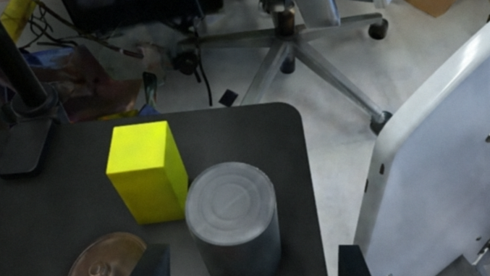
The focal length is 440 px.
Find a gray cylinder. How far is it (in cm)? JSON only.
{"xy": [243, 250], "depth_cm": 19.6}
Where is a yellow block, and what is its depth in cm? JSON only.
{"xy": [151, 166], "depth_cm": 22.3}
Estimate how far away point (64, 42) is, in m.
1.47
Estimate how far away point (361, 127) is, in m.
1.19
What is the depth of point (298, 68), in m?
1.35
